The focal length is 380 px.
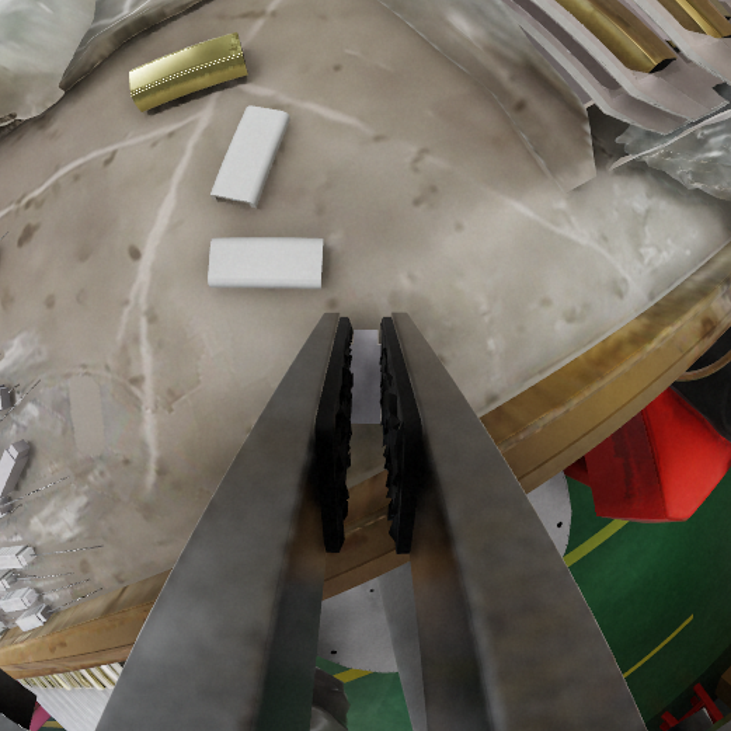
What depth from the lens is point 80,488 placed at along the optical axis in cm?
10.2

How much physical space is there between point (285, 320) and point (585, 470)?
0.559 meters

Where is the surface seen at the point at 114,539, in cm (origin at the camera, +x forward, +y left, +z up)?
(10.4, 8.9, -6.1)

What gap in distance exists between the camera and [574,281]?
11.5 cm

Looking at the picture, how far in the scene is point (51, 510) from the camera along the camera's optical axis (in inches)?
3.95

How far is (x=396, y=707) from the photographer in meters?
0.850

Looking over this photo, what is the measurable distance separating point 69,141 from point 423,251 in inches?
5.23

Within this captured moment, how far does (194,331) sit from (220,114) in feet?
0.233

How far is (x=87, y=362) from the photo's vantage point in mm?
99

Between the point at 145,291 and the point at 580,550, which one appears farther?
the point at 580,550

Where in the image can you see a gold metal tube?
(181, 75)

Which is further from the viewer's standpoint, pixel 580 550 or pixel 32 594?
pixel 580 550

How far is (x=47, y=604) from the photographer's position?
0.335 feet

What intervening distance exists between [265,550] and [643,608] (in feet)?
5.415

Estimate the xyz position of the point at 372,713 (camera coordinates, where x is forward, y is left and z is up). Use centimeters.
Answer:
(84.3, -3.1, -109.6)

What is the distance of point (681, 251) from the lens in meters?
0.121

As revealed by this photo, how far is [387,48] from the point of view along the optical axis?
10.1 cm

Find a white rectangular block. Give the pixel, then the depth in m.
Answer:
[232,263], 0.097 m

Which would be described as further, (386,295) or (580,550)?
(580,550)
